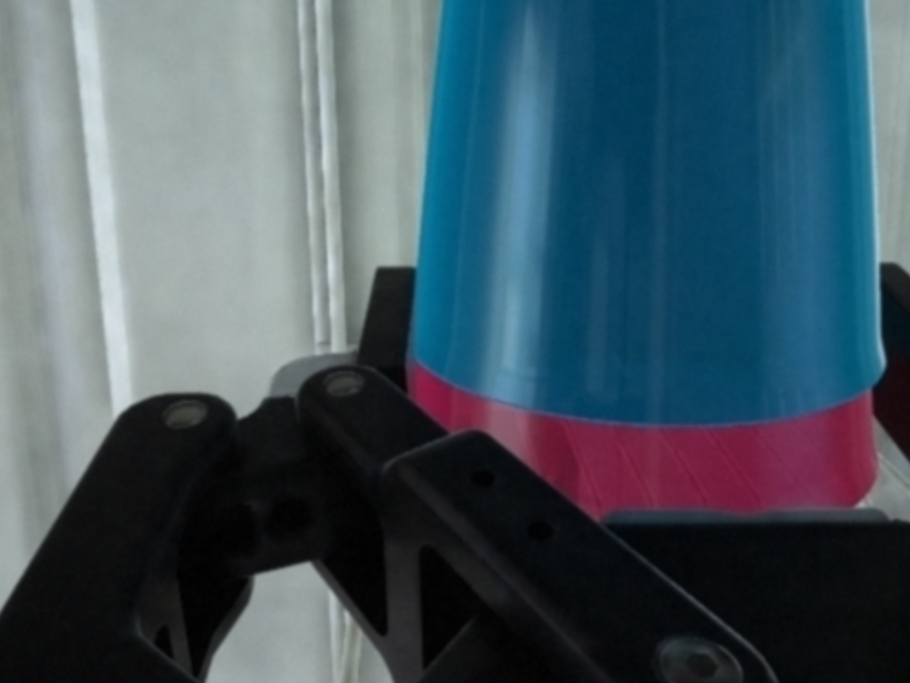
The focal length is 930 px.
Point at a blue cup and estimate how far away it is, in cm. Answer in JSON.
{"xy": [581, 168], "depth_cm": 11.9}
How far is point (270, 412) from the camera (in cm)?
12.0
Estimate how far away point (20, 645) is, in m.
0.077
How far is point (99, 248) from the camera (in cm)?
33.7
